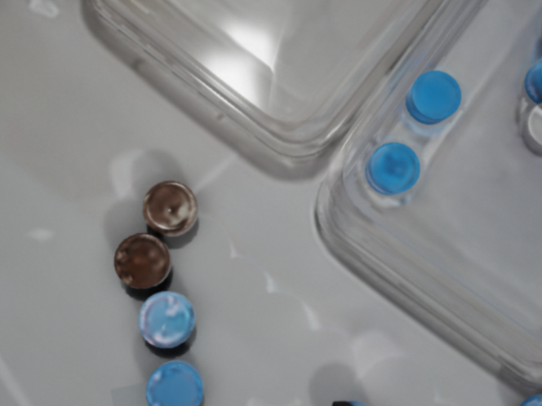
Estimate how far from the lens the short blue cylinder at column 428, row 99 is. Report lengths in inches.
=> 9.0 inches.
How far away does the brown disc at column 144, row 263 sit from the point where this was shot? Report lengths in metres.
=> 0.215 metres.
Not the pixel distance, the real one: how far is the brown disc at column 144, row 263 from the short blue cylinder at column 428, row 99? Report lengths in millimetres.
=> 120 millimetres.
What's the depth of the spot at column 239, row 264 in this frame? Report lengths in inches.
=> 9.0 inches.
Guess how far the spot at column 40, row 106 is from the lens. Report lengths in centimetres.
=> 23.3 centimetres.
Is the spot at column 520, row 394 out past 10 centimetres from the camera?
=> Yep.
